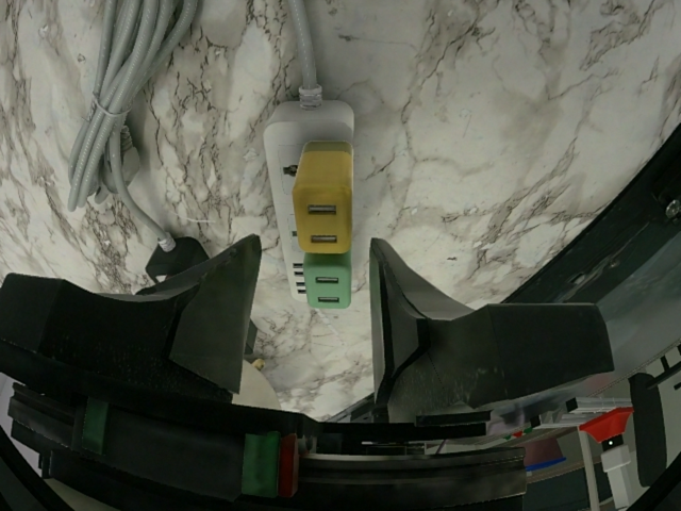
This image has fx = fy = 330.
What depth does the camera see the yellow plug at (333,160) at, in inches? Roughly is fine. Format: JSON
=> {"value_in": 6}
Taking depth into account, what's the distance between the yellow plug at (333,160) and point (246,63), in inches? Roughly is fine. Format: JSON
=> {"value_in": 3}
Can you measure point (572,165) to point (434,301), in inches? Roughly is fine. Format: JSON
=> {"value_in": 8}
Point (246,63) — depth, in inches? Roughly is fine. Format: JSON
=> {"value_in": 7}
depth from camera for point (550,207)
Use inches. Roughly is fine. Format: JSON
=> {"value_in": 9}
Could you work out the distance between point (421,64) and point (138,280), in inches? Roughly is fine. Format: JSON
=> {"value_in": 13}
Determine whether point (138,280) or point (176,265) is closer to the camera. Format: JSON
=> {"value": "point (176,265)"}
Depth estimate for point (572,165), please. Use inches. Roughly is fine. Format: JSON
=> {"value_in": 8}
